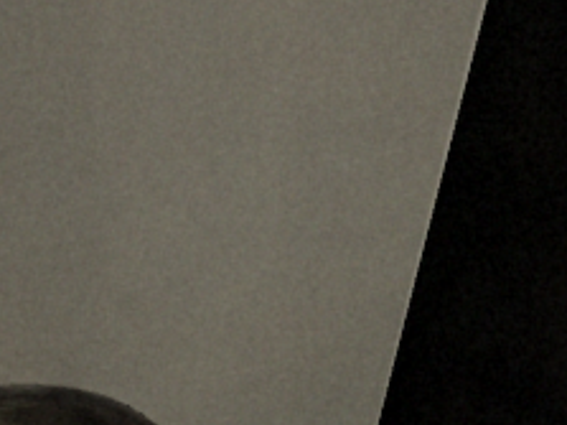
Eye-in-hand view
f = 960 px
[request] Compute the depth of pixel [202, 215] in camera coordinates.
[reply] About 14.0cm.
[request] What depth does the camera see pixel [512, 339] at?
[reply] Close to 21.7cm.
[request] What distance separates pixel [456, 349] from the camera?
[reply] 22.9cm.
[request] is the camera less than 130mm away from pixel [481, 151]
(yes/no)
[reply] No
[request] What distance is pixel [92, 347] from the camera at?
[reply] It's about 15.1cm away.
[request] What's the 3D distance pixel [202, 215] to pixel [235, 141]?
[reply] 1.3cm
